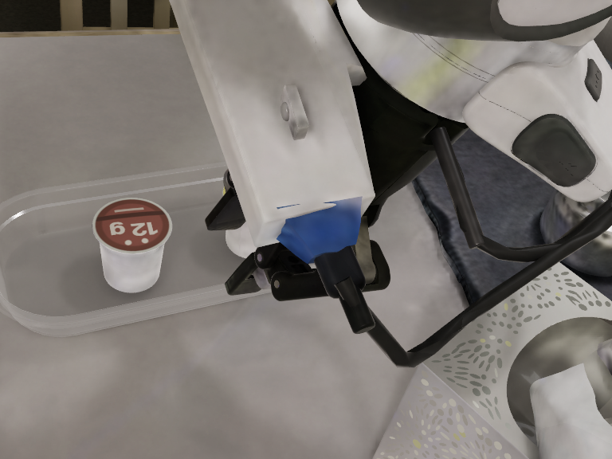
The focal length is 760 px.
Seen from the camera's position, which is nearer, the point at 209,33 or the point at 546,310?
the point at 209,33

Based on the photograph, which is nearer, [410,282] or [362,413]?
[362,413]

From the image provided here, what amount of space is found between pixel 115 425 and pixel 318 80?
265mm

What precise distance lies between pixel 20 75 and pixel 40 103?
4.1 cm

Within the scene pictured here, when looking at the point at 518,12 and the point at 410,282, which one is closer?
the point at 518,12

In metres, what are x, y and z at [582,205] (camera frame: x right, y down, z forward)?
(0.200, -0.017, 0.551)

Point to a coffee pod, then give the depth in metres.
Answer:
(131, 268), 0.470 metres

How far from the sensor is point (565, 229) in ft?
1.824

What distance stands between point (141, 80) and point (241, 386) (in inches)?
12.35

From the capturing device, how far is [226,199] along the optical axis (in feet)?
1.352

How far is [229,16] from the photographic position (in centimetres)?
25.3

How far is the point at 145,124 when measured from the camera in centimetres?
61.5

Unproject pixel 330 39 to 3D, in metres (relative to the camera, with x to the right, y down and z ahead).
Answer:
(0.008, -0.066, 0.265)

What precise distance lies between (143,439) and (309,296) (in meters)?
0.146

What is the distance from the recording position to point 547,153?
28.2cm

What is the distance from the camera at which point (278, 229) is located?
9.05 inches

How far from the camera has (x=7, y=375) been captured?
43.8 cm

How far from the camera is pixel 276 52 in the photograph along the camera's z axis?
0.817ft
